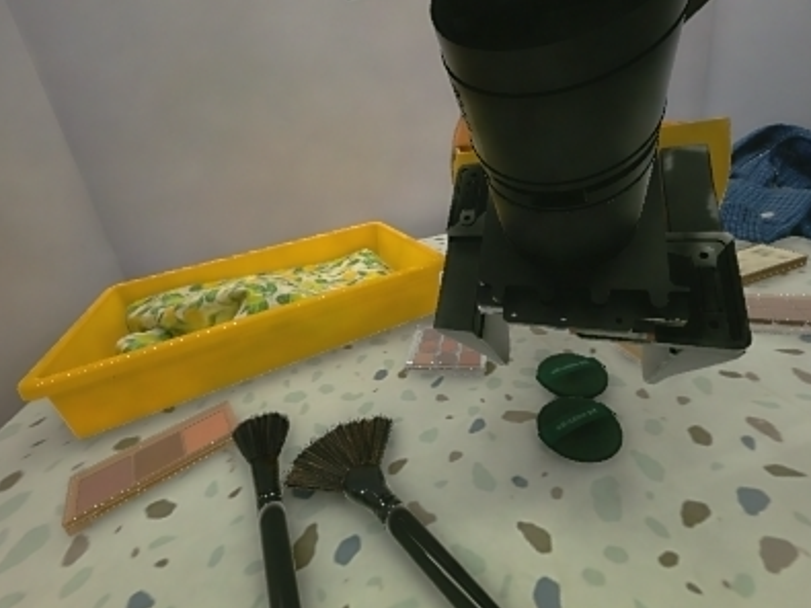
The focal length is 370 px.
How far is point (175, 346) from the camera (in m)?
0.31
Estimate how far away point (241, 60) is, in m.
0.58
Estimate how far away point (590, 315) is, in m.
0.15
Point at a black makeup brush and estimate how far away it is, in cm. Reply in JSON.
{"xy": [284, 590], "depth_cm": 17.2}
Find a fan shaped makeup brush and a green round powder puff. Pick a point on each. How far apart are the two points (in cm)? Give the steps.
Fan shaped makeup brush: pixel (364, 479), depth ≈ 22.0 cm
Green round powder puff: pixel (559, 424), depth ≈ 24.4 cm
Difference in the image plane ≈ 12.6 cm
Depth difference = 24.4 - 22.0 = 2.4 cm
Total distance = √(difference in the image plane² + depth difference²) = √(12.6² + 2.4²) = 12.8 cm
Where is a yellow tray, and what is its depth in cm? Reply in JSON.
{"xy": [144, 378], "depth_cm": 31.4}
